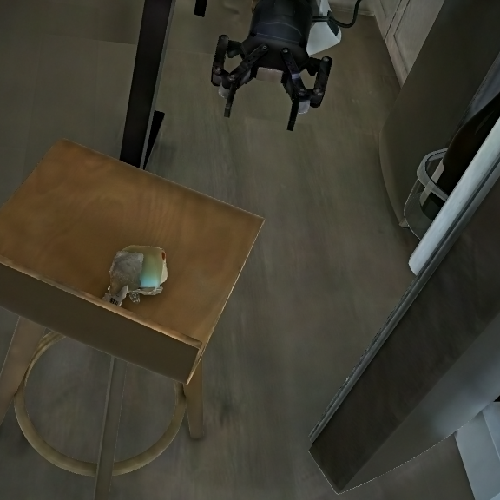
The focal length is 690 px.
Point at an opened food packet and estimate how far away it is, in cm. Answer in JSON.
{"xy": [146, 265], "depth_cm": 88.8}
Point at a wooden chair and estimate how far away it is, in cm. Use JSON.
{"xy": [88, 219], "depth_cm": 99.2}
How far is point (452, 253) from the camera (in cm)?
90.4
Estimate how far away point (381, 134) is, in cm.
212.2
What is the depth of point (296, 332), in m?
1.66
